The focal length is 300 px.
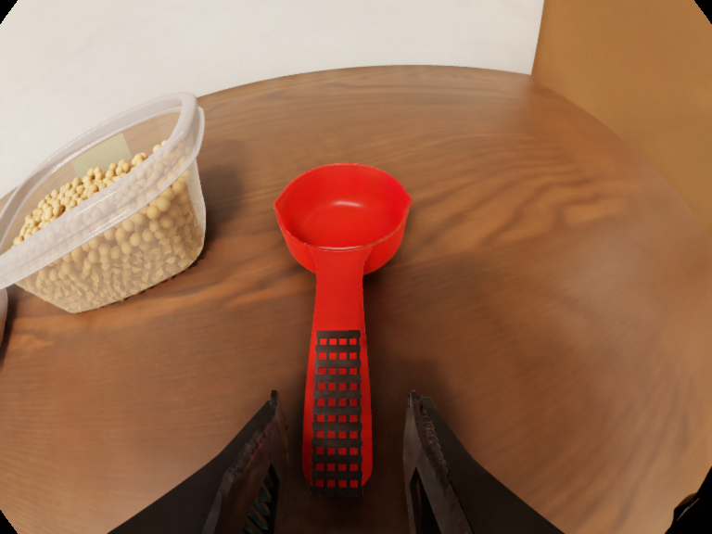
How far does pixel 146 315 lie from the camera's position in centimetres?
13.6

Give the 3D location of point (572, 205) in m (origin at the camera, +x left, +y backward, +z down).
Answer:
(-0.170, -0.187, -0.048)

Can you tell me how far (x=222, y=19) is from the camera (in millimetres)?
256

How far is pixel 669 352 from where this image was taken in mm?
110

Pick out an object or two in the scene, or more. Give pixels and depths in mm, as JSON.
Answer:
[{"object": "red scoop", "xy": [319, 212], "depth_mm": 173}]

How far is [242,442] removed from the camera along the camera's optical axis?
63 millimetres

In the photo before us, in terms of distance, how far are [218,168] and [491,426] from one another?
9.83 inches

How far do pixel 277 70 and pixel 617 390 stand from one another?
1.580 feet

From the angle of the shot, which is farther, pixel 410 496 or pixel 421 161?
pixel 421 161

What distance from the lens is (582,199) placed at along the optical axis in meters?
0.192

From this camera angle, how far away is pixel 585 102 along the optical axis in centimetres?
32.7

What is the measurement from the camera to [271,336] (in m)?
0.131

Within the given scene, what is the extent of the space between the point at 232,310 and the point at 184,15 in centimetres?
38.2

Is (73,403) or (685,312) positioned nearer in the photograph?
(73,403)

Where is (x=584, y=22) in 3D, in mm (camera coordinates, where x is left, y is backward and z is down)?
(-351, -244, -375)

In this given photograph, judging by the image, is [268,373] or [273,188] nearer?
[268,373]

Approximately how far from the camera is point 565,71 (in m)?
0.336

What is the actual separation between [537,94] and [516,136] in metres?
0.205
